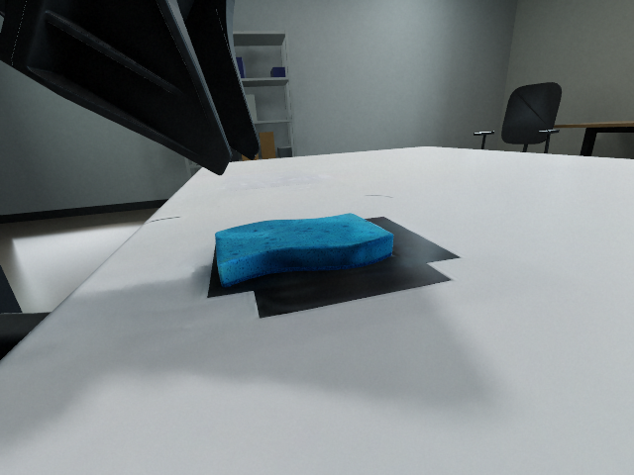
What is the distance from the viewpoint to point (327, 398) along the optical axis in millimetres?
97

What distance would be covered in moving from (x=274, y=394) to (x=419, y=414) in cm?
4.6

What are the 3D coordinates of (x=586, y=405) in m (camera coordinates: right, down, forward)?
(0.081, 0.050, 0.089)

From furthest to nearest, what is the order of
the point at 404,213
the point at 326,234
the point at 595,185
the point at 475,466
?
the point at 595,185, the point at 404,213, the point at 326,234, the point at 475,466

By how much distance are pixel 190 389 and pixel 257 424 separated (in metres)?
0.03

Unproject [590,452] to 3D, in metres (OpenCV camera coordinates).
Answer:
(0.070, 0.055, 0.077)

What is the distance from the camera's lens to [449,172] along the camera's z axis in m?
0.51

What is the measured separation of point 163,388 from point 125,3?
14.8 cm

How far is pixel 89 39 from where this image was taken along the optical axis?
0.11 m

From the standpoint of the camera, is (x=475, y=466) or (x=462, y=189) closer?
(x=475, y=466)

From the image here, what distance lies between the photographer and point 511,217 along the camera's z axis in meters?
0.26

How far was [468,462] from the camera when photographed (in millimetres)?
76

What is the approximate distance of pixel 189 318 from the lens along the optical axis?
0.14m

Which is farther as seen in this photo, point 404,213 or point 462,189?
point 462,189

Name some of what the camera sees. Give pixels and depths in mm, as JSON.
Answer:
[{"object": "blue sponge", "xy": [347, 240], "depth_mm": 185}]

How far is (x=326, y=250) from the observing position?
0.18 meters

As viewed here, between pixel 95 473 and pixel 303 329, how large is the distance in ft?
0.25

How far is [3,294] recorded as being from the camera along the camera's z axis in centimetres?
62.9
